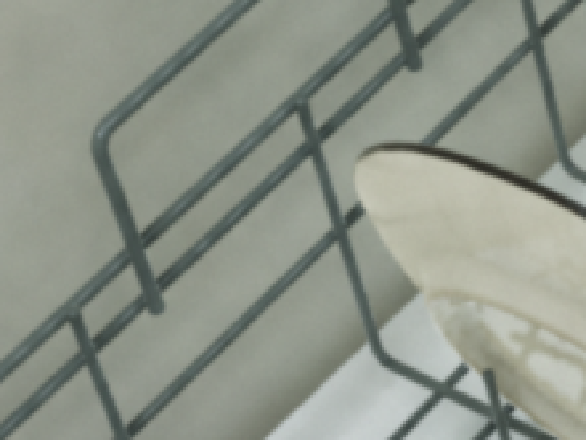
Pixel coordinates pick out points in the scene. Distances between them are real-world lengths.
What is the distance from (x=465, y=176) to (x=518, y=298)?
40 millimetres

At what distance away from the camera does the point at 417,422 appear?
1105 millimetres

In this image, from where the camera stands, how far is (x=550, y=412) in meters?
1.010

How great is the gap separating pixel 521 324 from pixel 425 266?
3.6cm

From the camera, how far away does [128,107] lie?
38.58 inches

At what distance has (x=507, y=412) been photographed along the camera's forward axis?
1.097 meters

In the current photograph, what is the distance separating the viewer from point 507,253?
0.899 metres

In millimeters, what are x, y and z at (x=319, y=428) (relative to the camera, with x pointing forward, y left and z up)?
(1158, -10, -75)

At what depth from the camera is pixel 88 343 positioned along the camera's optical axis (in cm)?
100.3

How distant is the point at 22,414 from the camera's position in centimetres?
99.7

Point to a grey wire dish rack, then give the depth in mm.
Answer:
[78, 300], 999 mm

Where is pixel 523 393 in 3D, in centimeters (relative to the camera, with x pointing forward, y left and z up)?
(100.7, -7.3, -5.5)

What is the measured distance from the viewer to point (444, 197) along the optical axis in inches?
35.79
